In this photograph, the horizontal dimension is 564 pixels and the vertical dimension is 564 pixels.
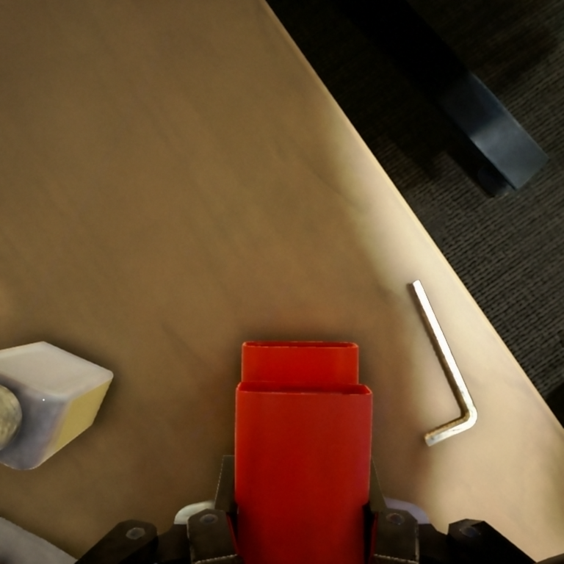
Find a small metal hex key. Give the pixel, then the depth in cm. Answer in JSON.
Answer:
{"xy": [446, 433], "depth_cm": 20.3}

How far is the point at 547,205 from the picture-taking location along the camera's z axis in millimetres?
982

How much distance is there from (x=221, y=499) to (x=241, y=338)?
0.061m

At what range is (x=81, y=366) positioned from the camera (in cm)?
19.4

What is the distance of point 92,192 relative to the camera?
207 mm

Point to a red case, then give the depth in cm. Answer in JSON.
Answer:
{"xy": [260, 354], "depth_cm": 18.2}

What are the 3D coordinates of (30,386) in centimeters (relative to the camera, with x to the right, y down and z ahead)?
(-7.1, 3.0, 15.3)

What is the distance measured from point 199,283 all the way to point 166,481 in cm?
7.6

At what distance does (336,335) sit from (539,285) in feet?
2.922

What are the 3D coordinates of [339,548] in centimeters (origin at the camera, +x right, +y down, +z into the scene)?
(1.7, 7.9, 16.1)

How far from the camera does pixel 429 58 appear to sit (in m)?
0.890

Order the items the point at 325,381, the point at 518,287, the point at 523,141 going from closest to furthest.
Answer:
the point at 325,381 < the point at 523,141 < the point at 518,287

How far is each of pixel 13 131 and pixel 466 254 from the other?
2.908ft

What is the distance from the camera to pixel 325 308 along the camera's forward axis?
20.8cm

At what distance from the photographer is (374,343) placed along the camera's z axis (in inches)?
8.18

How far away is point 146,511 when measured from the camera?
0.676ft

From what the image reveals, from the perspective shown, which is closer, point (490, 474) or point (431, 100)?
point (490, 474)

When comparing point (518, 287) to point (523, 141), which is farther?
point (518, 287)

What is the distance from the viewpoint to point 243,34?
20.9 centimetres
